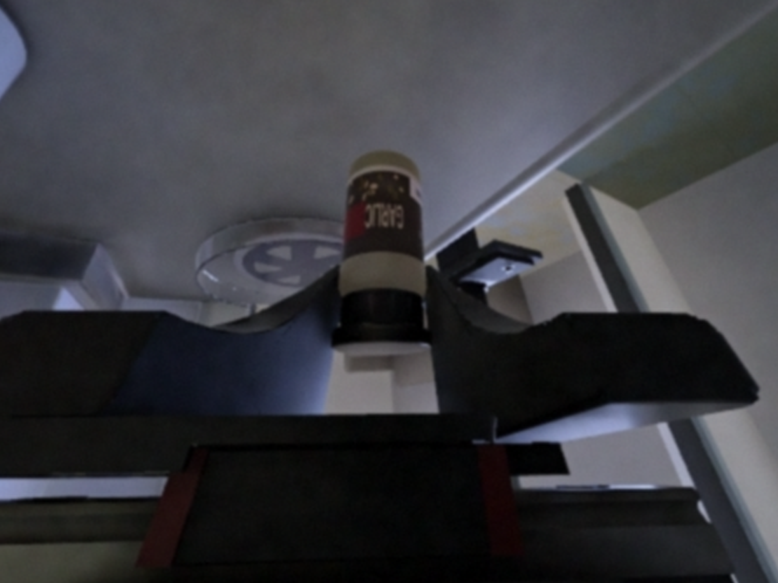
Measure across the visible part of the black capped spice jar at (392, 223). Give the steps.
Physical size ≈ 3.7 cm
Edges: (344, 223), (421, 223)
Size in pixels = 421 - 344 = 77 px
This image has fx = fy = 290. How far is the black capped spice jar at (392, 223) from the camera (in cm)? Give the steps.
Distance = focal length × physical size / size in pixels = 290 × 3.7 / 77 = 13.9 cm
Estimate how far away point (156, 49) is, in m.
0.141
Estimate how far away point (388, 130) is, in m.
0.197
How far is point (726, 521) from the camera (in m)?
1.003
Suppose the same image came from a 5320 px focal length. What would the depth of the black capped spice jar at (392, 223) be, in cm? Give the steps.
Distance = focal length × physical size / size in pixels = 5320 × 3.7 / 77 = 255.6 cm
